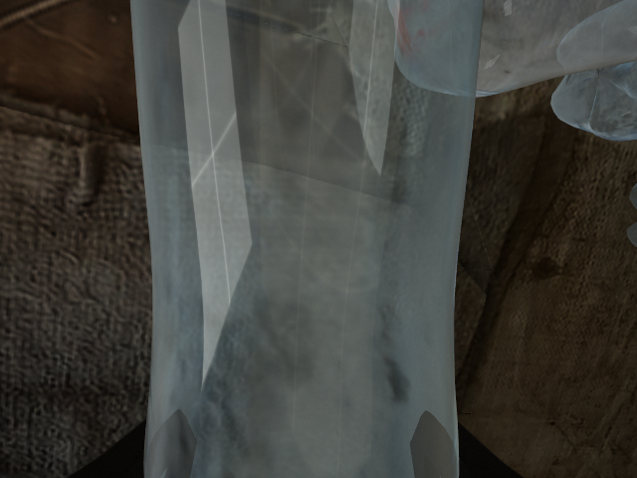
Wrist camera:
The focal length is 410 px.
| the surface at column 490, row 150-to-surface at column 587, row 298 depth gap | 4.0cm |
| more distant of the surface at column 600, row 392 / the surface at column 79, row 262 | The surface at column 600, row 392 |
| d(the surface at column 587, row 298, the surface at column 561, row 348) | 3.6cm |
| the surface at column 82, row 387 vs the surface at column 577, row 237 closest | The surface at column 82, row 387 |
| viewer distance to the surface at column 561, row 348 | 26.3cm |
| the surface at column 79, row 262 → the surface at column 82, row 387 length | 6.4cm |
